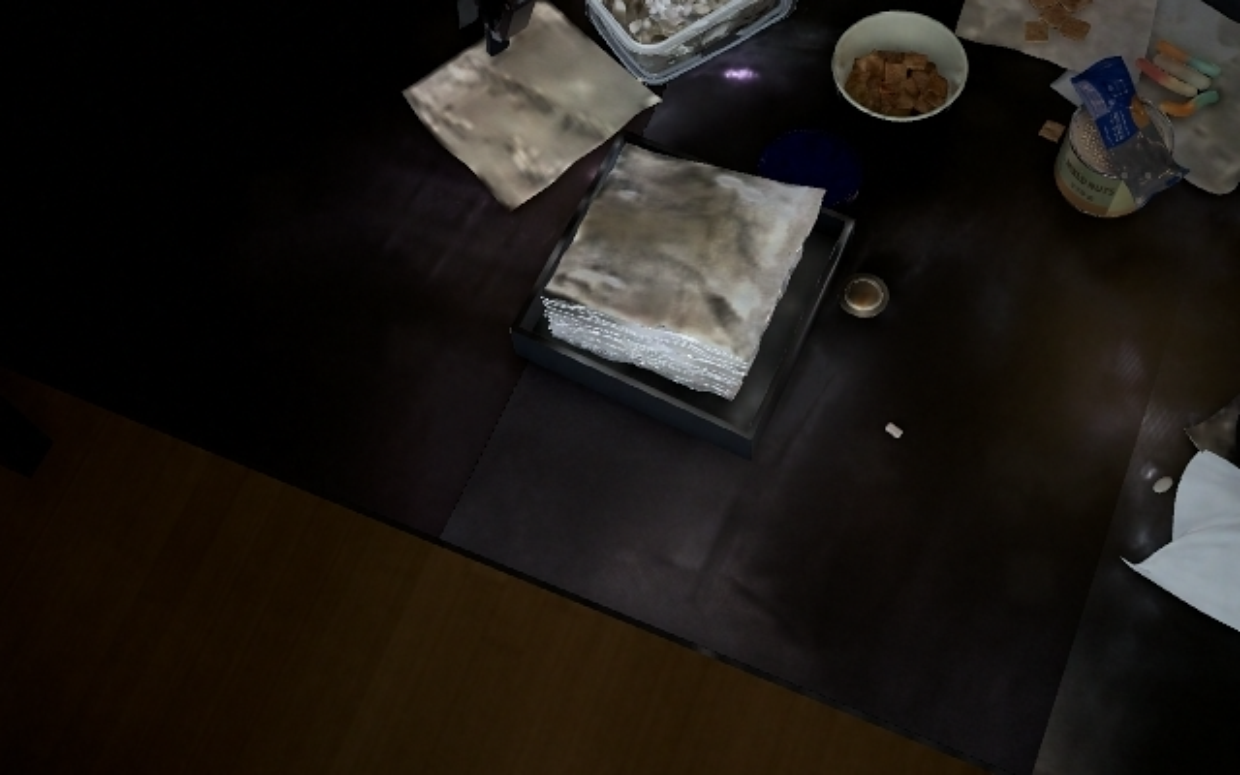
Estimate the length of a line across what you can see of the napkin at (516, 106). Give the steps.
Actual size ≈ 17.2 cm
Edges: (454, 154), (598, 45)
Apparent size = √((598 − 454)² + (154 − 45)²) = 181 px
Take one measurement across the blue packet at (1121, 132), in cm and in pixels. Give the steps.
Actual size ≈ 4.2 cm
Edges: (1104, 143), (1148, 116)
Apparent size = √((1148 − 1104)² + (143 − 116)²) = 52 px
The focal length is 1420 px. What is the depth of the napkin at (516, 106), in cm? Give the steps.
Distance from the camera = focal length × actual size ÷ apparent size = 1420 × 17.2 ÷ 181 = 134.9 cm
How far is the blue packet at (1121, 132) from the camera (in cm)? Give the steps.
Distance from the camera = focal length × actual size ÷ apparent size = 1420 × 4.2 ÷ 52 = 114.7 cm
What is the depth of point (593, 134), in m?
1.276
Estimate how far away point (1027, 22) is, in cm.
129.1
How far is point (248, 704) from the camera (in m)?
1.835
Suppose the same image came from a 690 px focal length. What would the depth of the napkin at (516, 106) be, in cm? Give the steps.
Distance from the camera = focal length × actual size ÷ apparent size = 690 × 17.2 ÷ 181 = 65.6 cm
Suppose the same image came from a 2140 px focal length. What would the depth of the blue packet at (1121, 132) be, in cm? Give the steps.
Distance from the camera = focal length × actual size ÷ apparent size = 2140 × 4.2 ÷ 52 = 172.8 cm
